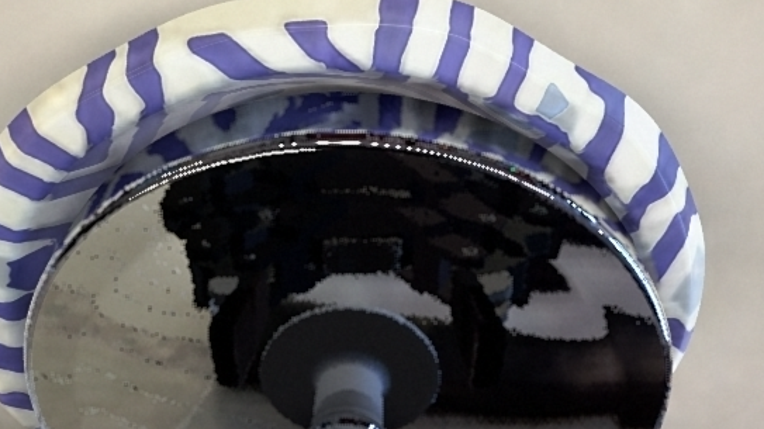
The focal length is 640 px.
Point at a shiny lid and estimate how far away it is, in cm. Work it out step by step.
Location: (493, 324)
Edges: (31, 400), (652, 281)
Size in the image = √((652 - 31)² + (400 - 281)²) = 632 px
Actual size ≈ 11.8 cm
Depth = focal length × actual size / size in the image = 640 × 11.8 / 632 = 11.9 cm
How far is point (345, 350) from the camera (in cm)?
11.5
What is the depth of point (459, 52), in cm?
9.7
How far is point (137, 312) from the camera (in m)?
0.113
